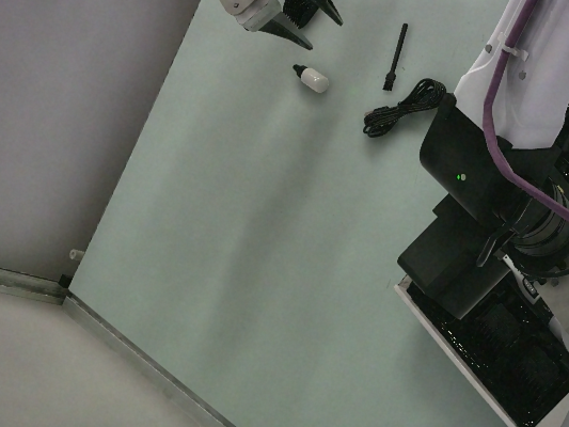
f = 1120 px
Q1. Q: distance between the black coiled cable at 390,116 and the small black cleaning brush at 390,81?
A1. 0.05 m

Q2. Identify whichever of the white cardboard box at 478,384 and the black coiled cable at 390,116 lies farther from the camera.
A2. the black coiled cable

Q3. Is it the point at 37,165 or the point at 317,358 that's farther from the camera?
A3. the point at 37,165

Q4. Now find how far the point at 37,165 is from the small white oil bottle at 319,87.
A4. 0.43 m

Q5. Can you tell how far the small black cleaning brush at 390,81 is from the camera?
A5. 1.28 m

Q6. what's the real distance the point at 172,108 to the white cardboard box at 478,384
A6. 0.65 m

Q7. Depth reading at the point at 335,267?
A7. 1.28 m

